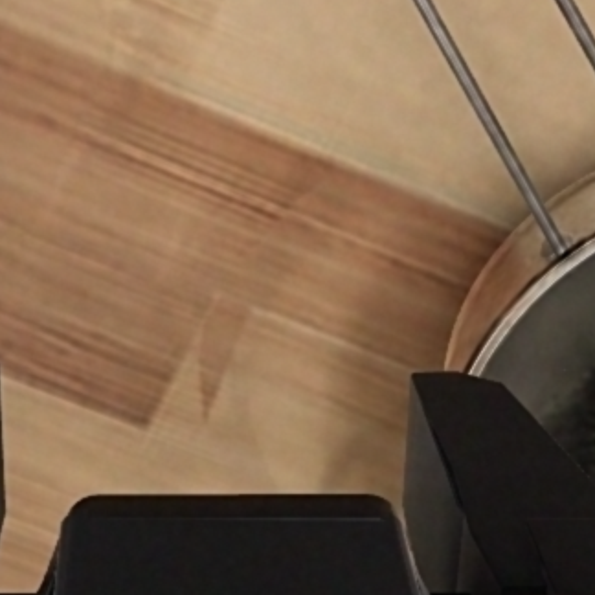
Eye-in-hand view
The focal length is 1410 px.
The front-to-back separation from pixel (507, 449) back to pixel (489, 331) is 4.0 cm.
The front-to-back separation from pixel (190, 544) back to pixel (594, 575) is 3.4 cm.
The front-to-back separation from pixel (92, 515) back to pixel (531, 245) is 10.5 cm.
From the look of it, pixel (412, 533) is 18.7 cm from the camera.
